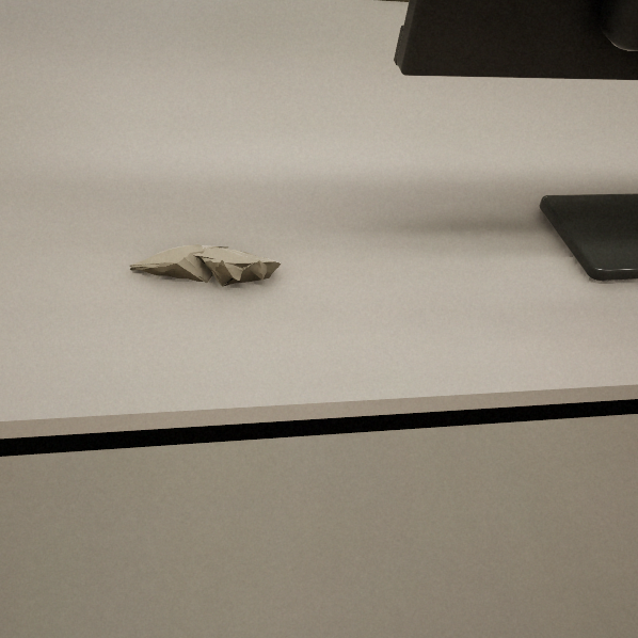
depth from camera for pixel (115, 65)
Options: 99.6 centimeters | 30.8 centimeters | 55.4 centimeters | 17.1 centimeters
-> 55.4 centimeters
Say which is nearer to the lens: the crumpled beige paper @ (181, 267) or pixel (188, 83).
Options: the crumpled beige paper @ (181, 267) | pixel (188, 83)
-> the crumpled beige paper @ (181, 267)
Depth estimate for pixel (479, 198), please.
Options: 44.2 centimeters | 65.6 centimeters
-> 44.2 centimeters
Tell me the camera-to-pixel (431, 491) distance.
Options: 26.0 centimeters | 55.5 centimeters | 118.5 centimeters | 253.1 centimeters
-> 26.0 centimeters
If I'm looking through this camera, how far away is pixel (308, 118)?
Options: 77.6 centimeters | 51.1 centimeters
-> 51.1 centimeters
